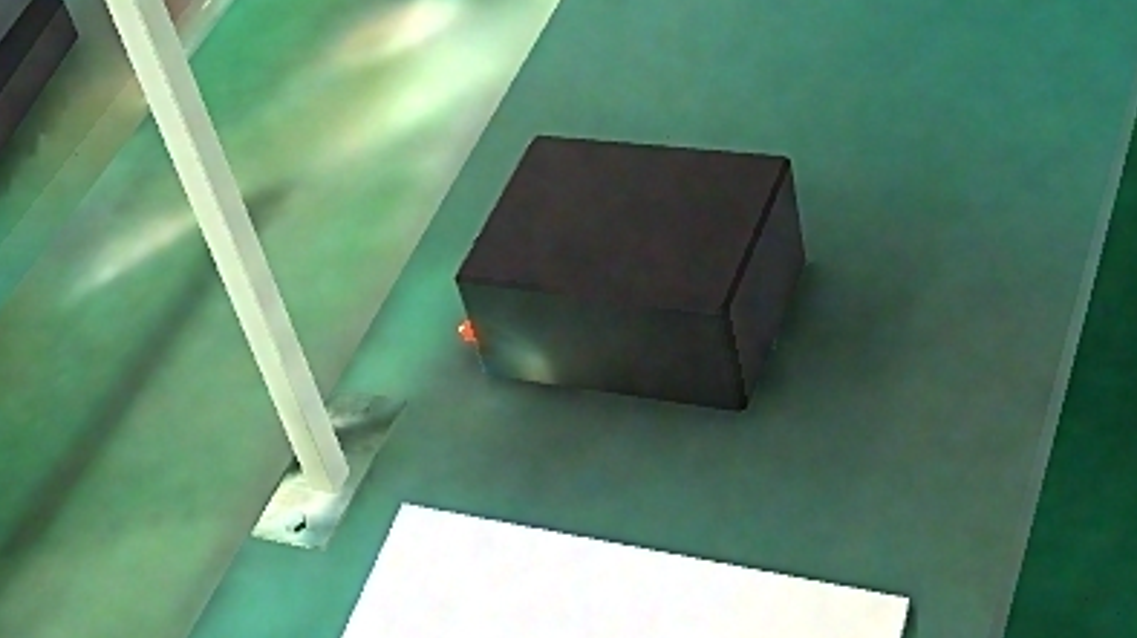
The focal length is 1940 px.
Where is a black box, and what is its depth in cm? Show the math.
Pixel: (705, 243)
Endpoints: (473, 243), (793, 288)
Span in the image = √((793 - 473)² + (288 - 243)²) = 323 px
Physical span ≈ 17.2 cm
Depth = focal length × physical span / span in the image = 1940 × 17.2 / 323 = 103.3 cm
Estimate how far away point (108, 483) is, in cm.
108.1
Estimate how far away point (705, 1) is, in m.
1.268
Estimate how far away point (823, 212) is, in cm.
109.0
